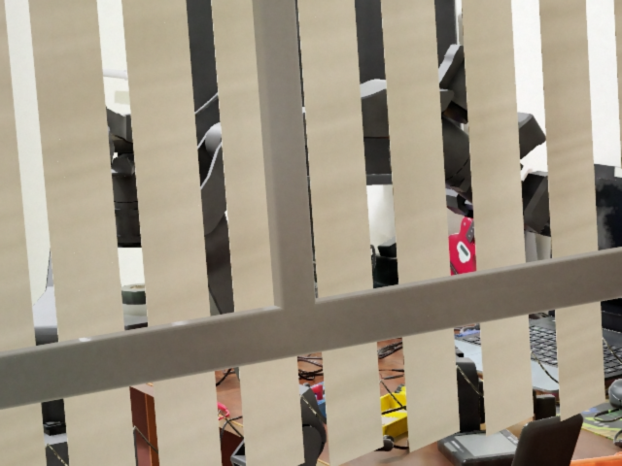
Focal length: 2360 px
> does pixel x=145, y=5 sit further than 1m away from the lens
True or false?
true
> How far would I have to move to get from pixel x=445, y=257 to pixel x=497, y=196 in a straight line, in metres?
Roughly 0.07m in a straight line.
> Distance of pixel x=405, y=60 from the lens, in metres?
About 1.90m.
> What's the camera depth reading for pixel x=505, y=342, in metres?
I'd estimate 1.98m.
